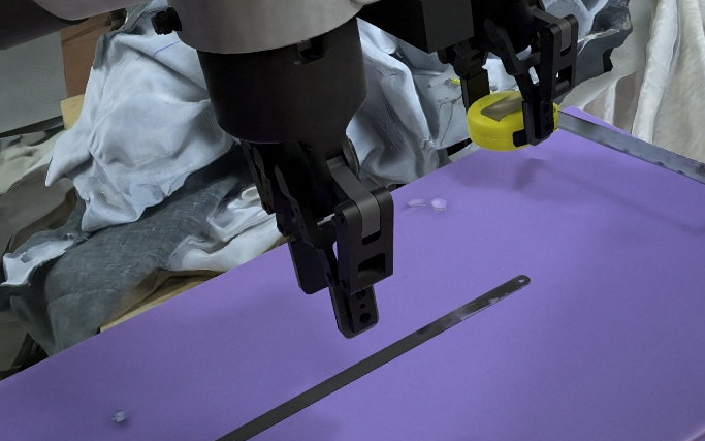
- straight-line distance the thin metal blade near (514, 285) to the yellow tape measure near (683, 165): 0.141 metres
- distance camera to the yellow tape measure near (683, 165): 0.636 metres
- closest to lens, the thin metal blade near (514, 285) or the dark grey fabric near (128, 255): The thin metal blade
- sensor-to-spot at (541, 209) distance: 0.710 metres
